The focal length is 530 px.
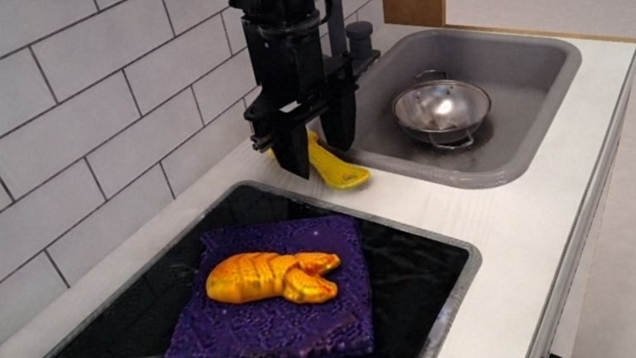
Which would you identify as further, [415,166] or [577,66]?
[577,66]

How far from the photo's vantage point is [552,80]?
518mm

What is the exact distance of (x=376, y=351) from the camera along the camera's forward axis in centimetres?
26.8

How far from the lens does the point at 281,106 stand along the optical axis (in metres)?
0.340

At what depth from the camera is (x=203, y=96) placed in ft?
1.338

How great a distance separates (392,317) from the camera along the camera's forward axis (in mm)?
283

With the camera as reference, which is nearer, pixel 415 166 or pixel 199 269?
pixel 199 269

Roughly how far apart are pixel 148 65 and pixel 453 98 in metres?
0.311

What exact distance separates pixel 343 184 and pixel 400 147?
0.150 m

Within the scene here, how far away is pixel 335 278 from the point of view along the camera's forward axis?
29.8 centimetres

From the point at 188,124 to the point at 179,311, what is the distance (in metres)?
0.151

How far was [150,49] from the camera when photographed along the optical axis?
35.7cm

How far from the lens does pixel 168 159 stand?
392mm

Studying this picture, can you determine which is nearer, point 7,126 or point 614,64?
point 7,126

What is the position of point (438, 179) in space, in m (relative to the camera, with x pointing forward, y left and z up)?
(0.372, -0.085, -0.001)

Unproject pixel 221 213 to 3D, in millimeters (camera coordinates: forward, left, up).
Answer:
(378, 69, -25)

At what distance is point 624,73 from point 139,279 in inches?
16.72

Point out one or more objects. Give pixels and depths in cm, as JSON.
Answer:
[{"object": "yellow utensil", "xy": [338, 168], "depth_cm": 39.9}, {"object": "orange-yellow toy", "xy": [257, 274], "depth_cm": 28.7}, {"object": "silver dish", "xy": [440, 111], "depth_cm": 54.1}]
